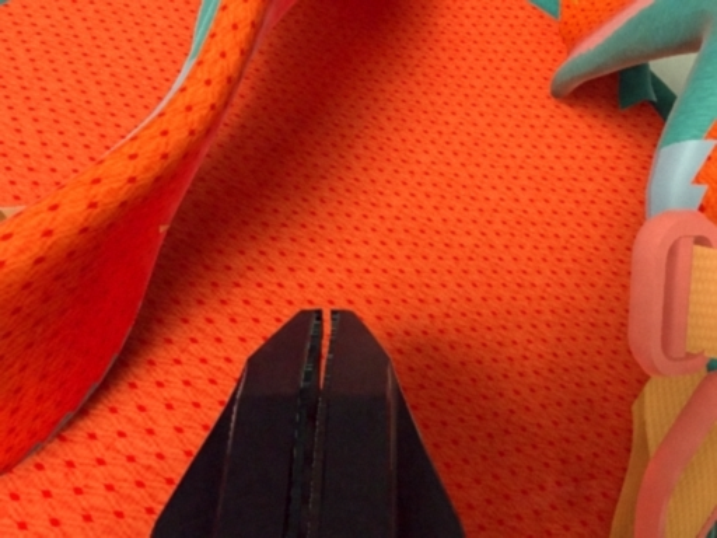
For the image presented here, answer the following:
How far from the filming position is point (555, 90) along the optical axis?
7.35 inches

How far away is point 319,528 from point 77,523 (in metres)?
0.07

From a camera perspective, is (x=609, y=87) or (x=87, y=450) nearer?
(x=87, y=450)

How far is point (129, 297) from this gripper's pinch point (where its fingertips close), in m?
0.04

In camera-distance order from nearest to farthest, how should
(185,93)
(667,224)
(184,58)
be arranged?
(667,224) < (185,93) < (184,58)

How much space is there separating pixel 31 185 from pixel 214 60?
71 millimetres

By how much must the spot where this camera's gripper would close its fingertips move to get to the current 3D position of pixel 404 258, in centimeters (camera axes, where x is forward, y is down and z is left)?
(5.4, -1.0, -1.6)

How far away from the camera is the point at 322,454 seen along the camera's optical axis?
0.07 metres

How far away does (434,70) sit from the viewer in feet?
0.65

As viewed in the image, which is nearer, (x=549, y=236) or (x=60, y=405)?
(x=60, y=405)

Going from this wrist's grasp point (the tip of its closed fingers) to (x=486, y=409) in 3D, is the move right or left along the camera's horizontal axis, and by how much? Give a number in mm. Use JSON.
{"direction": "right", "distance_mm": 33}

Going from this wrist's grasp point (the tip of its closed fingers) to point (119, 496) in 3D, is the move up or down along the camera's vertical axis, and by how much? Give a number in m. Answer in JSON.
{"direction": "down", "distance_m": 0.033}

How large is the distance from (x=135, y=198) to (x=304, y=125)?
3.34 inches

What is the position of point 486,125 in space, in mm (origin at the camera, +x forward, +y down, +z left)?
(188, -40, -36)

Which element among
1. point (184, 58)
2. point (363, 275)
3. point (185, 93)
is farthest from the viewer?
point (184, 58)

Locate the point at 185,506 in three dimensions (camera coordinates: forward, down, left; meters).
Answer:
(0.073, 0.026, 0.019)

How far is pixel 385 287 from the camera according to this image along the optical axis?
156mm

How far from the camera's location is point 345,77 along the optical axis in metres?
0.19

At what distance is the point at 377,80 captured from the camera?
19.2 centimetres

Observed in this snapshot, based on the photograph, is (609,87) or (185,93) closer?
(185,93)

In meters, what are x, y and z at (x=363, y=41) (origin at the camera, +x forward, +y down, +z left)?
(0.199, -0.067, -0.001)

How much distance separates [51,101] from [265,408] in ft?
0.42

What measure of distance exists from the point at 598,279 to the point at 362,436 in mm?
116

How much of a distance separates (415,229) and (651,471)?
89 millimetres

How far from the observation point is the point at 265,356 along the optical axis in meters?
0.09

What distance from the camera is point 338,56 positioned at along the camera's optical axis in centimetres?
19.5

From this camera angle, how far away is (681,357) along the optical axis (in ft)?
0.29
